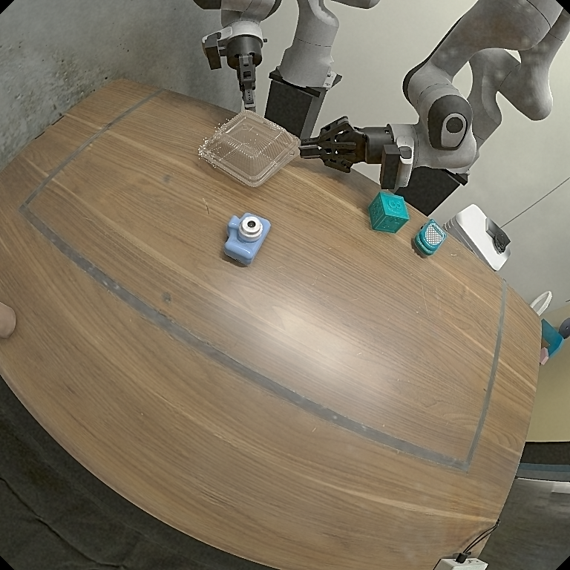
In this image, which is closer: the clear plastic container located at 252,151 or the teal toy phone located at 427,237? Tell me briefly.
Going with the clear plastic container.
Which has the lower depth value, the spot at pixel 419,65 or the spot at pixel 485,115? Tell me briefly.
the spot at pixel 419,65
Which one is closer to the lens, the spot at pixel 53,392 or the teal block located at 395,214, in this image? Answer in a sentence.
The spot at pixel 53,392 is closest.
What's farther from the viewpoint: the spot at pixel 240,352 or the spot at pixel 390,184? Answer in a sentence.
The spot at pixel 390,184 is deeper.
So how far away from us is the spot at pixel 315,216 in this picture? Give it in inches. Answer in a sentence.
The spot at pixel 315,216 sits about 18.8 inches away.
